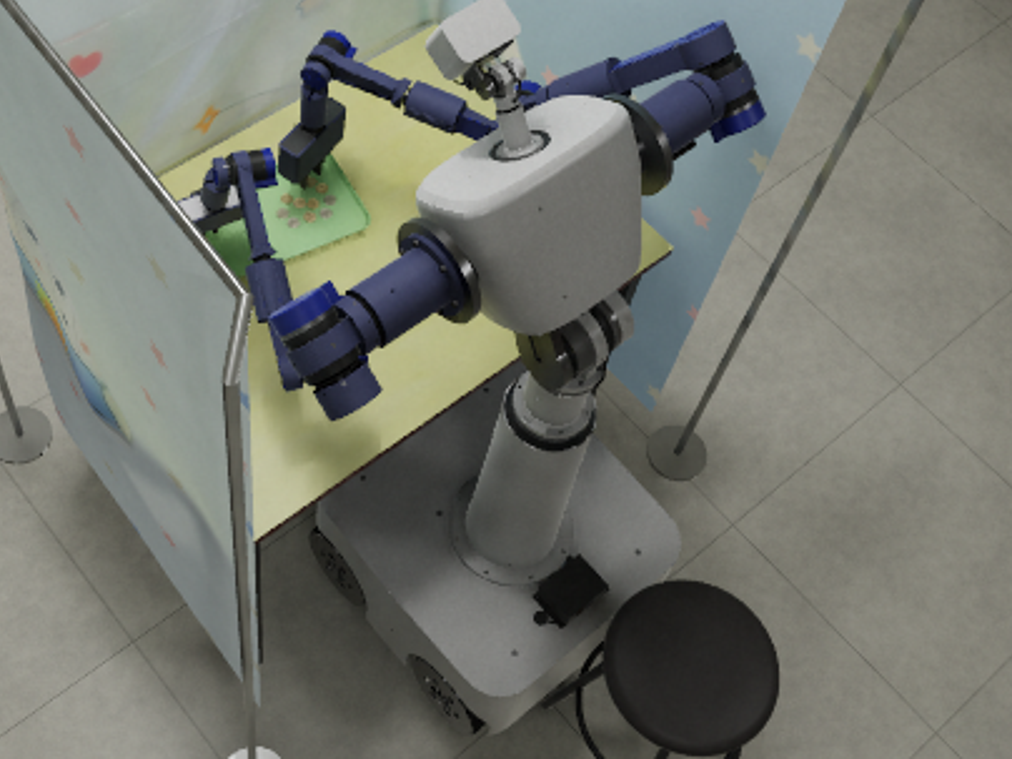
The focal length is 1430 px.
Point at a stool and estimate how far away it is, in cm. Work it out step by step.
Position in the image: (660, 647)
Edges: (607, 628), (748, 743)
Size in pixels = √((748 − 607)² + (743 − 628)²) = 182 px
Physical size ≈ 31.0 cm
Distance = focal length × physical size ÷ size in pixels = 1430 × 31.0 ÷ 182 = 243.6 cm
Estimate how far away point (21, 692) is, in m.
2.883
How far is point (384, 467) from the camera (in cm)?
288.0
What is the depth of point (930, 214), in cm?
375.9
